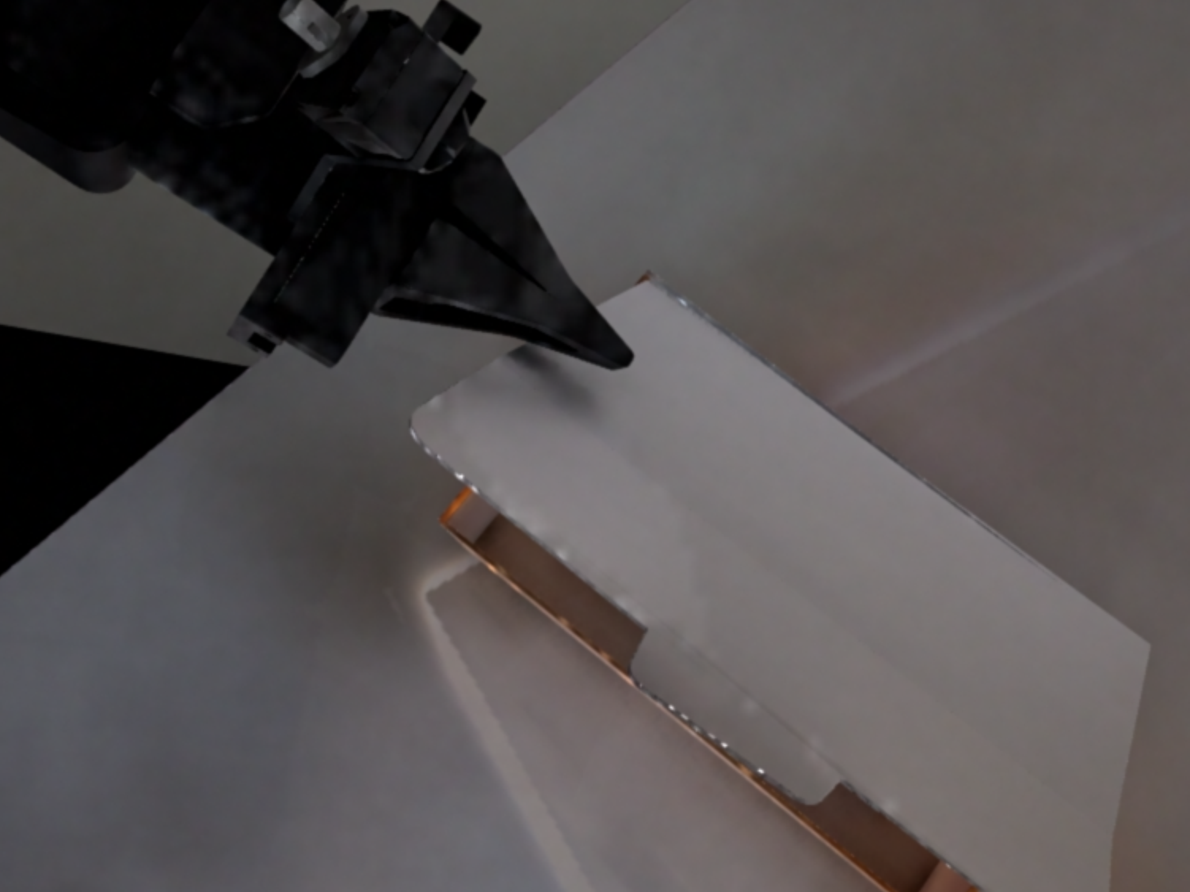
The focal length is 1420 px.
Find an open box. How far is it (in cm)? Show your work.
Location: (688, 488)
Opposite edges: (480, 367), (1112, 840)
Apparent size = √((1112 − 480)² + (840 − 367)²) = 789 px
Actual size ≈ 21.8 cm
Distance from the camera = focal length × actual size / apparent size = 1420 × 21.8 / 789 = 39.2 cm
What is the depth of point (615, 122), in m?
0.61
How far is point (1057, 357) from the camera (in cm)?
58.8
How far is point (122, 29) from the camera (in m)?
0.36
